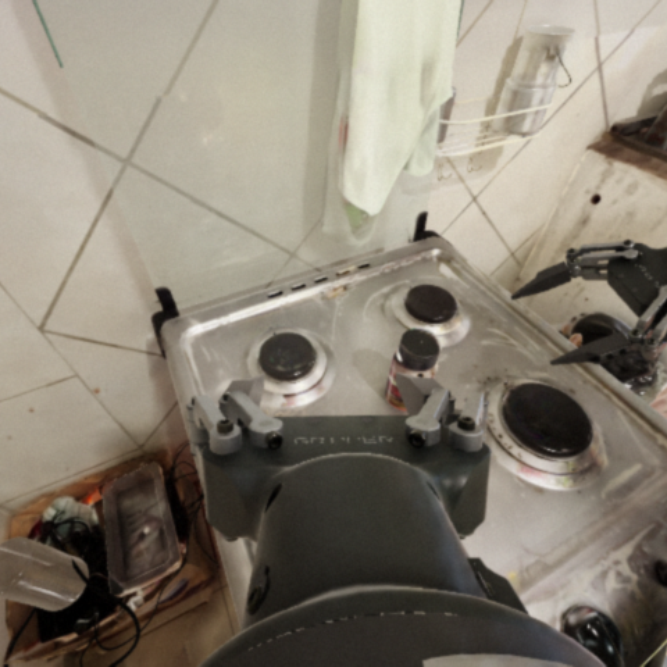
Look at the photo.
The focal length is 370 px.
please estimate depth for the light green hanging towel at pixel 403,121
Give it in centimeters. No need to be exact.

52 centimeters.

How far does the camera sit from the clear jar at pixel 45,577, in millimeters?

738 millimeters.

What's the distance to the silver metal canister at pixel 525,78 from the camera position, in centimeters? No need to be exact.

64 centimeters.

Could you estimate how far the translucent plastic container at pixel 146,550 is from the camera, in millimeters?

886 millimeters.

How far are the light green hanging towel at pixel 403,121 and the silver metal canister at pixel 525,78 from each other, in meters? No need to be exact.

0.30 meters.

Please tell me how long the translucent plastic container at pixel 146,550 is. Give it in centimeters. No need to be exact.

27 centimeters.

